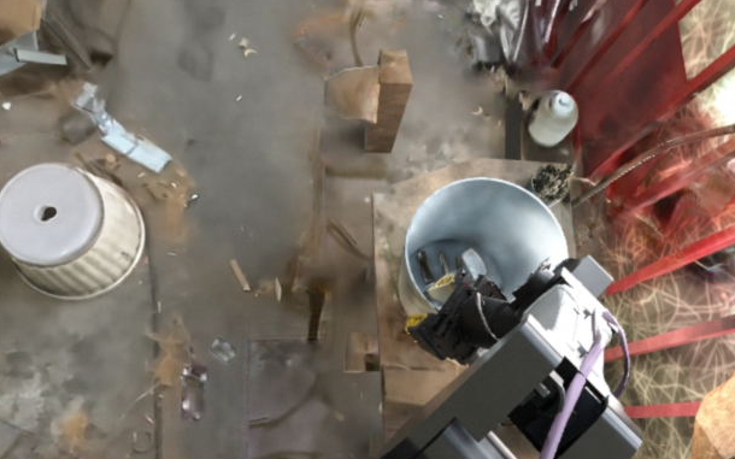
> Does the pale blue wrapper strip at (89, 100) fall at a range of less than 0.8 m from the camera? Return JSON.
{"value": false}
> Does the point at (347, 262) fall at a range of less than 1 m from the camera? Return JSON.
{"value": false}
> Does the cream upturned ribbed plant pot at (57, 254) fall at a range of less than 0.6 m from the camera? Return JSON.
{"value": false}
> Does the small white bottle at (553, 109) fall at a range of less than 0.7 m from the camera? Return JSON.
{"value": false}
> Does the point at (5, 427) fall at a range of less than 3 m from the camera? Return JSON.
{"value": true}
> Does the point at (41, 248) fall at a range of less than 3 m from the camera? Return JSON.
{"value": true}
